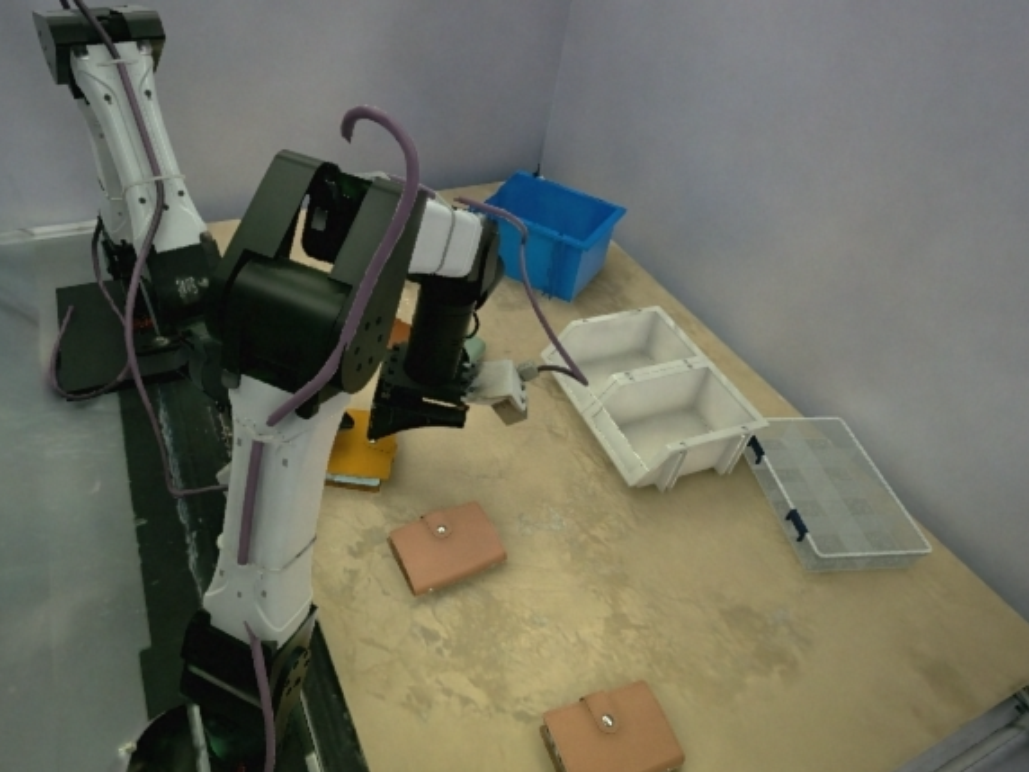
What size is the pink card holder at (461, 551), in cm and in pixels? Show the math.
Real span: about 10.9 cm
Edges: (399, 565), (493, 525)
Span in the image = sqrt((493 - 399)^2 + (565 - 525)^2) = 102 px
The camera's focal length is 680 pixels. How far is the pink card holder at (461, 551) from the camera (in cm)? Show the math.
Distance = focal length * real span / span in the image = 680 * 10.9 / 102 = 72.7 cm
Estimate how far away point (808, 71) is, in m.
0.836
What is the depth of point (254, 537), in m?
0.434
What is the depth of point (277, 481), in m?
0.416
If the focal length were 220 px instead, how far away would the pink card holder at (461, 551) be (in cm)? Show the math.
Distance = focal length * real span / span in the image = 220 * 10.9 / 102 = 23.5 cm
